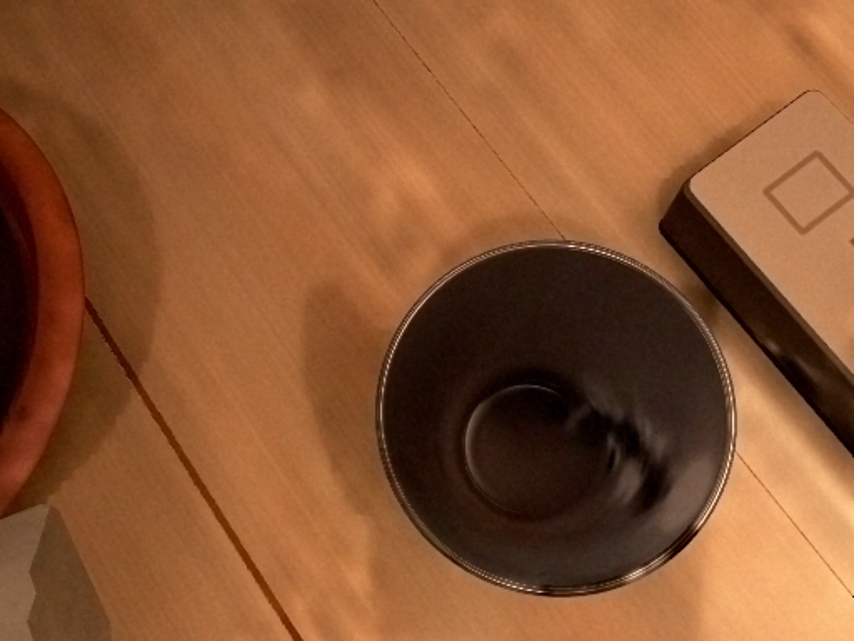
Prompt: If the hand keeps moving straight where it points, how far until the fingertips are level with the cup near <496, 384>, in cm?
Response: 13.8 cm

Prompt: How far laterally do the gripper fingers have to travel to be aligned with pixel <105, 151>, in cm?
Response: left 12.9 cm

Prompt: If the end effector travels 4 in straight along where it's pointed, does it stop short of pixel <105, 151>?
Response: yes

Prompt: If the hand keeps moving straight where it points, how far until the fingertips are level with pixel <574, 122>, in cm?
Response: 21.4 cm

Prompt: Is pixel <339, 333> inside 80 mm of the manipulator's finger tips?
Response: no

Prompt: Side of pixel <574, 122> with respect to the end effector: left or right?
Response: right

